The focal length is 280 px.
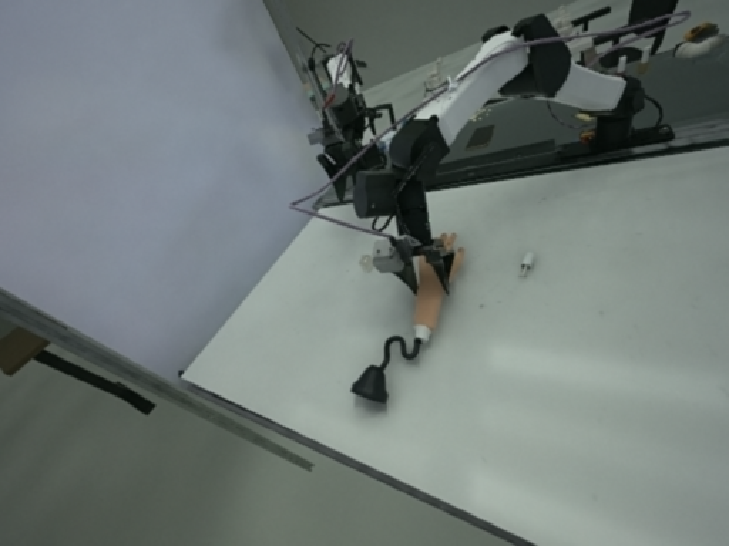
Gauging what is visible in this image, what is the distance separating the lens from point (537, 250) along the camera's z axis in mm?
525

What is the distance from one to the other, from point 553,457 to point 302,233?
87.6 centimetres

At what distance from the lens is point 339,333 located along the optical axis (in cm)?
57.9

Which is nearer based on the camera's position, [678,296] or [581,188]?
[678,296]

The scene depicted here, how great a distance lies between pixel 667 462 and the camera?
27.8cm

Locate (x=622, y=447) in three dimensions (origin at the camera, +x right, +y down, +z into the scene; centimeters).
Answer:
(27.8, 18.7, 29.8)

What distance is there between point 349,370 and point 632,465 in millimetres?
376

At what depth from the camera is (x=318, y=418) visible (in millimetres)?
463

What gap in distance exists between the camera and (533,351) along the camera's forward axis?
402mm

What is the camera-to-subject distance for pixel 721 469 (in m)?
0.261

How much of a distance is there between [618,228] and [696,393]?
29.3 centimetres

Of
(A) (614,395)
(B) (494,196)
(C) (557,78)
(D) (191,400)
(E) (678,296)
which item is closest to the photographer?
(A) (614,395)

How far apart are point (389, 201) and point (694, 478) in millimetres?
447

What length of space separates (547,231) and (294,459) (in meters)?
1.155

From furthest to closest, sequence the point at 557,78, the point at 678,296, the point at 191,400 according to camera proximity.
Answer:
the point at 191,400 > the point at 557,78 > the point at 678,296

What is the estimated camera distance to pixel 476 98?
1.394 feet

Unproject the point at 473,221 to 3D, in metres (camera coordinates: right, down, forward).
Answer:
(0.260, -0.124, 0.662)

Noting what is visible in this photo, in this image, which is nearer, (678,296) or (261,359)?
(678,296)

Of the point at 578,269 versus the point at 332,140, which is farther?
the point at 332,140

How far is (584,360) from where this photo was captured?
14.51 inches

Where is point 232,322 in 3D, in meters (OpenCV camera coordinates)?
(-0.366, 0.137, 0.770)

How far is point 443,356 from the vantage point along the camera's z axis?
0.452 m

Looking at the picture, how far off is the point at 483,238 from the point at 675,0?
1.777 meters
